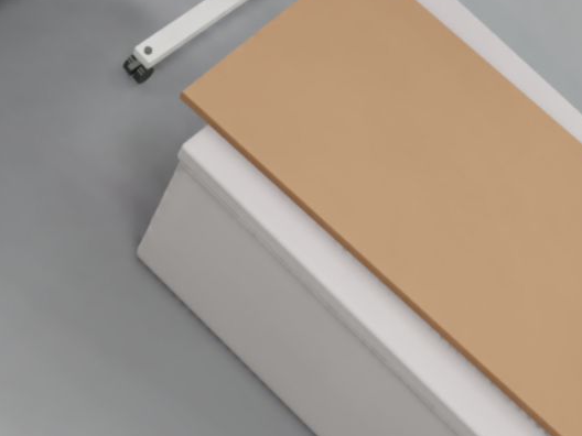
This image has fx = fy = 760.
(1) From where this photo was taken, how far away is the brown board seen at 347,144?
Solution: 3.5 feet or so.
(2) At what distance from the camera does the point at 10,230 appear?
Solution: Estimated at 4.1 feet.
(3) Measure the brown board seen at 347,144 to the point at 219,308, straight line.
Solution: About 1.2 feet, straight-line.
(4) How far away from the viewer does the point at 153,414 sit?
Solution: Around 4.0 feet.
